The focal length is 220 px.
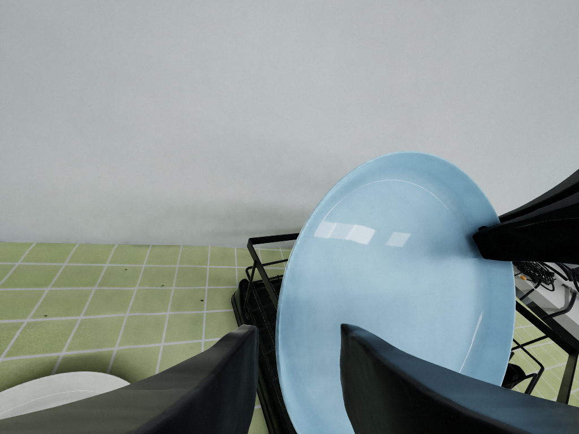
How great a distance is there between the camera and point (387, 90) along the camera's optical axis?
0.303m

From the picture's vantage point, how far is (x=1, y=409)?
0.182m

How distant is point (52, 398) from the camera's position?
0.199 meters

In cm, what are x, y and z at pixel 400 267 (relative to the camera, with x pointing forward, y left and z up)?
(14.4, -7.3, -3.4)

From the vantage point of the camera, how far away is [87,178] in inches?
10.92

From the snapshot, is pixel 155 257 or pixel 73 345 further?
pixel 155 257

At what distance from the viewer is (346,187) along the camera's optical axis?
12.9cm

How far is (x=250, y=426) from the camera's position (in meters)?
0.235

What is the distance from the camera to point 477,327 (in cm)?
16.8

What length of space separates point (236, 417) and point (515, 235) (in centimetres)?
19.2

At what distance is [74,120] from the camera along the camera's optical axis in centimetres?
23.6

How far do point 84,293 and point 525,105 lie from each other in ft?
2.466

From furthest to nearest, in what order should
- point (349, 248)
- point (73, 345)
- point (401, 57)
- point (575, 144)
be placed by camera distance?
point (575, 144), point (401, 57), point (73, 345), point (349, 248)

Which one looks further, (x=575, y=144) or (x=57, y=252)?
(x=575, y=144)

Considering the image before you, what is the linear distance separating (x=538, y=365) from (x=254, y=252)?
623 mm

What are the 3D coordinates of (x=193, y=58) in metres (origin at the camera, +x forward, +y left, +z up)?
(0.228, 0.101, 0.167)

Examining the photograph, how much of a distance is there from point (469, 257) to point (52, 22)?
402 mm

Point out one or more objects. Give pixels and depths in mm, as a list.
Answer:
- black dish rack [281, 238]: 303 mm
